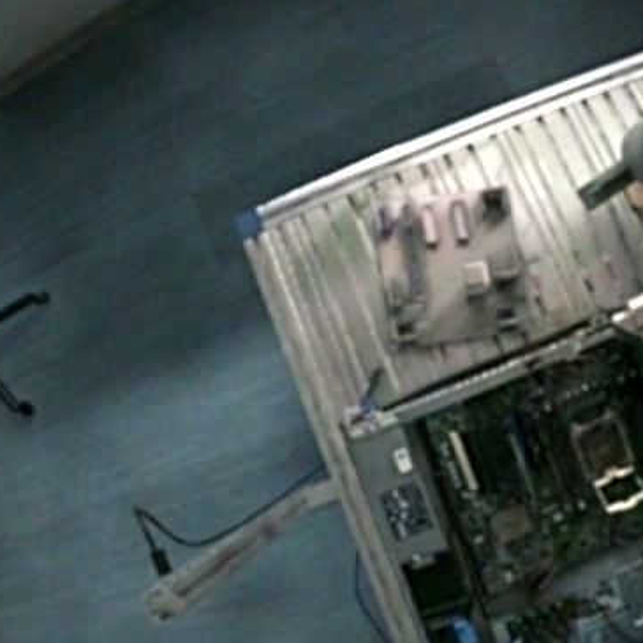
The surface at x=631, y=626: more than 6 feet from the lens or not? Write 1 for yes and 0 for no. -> 0
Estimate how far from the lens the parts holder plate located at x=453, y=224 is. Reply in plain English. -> It's about 3.1 feet away.
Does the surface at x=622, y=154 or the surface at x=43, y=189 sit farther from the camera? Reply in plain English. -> That would be the surface at x=43, y=189.
